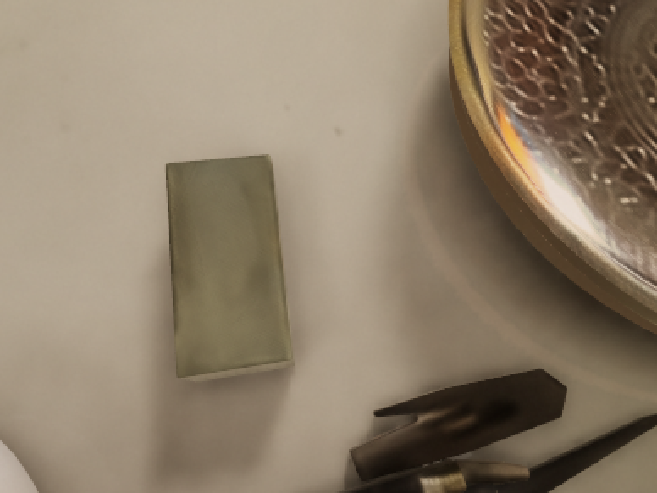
The segment joining the surface at (512, 485) and the grey rectangular block at pixel (237, 271) has a length of 0.160 m.
The camera's distance to the grey rectangular block at pixel (237, 271) comes out to 0.175 m.
The surface at (541, 100) appears at a camera distance of 0.221 m.
In this image, the depth of the surface at (615, 190) is roughly 0.203 m.
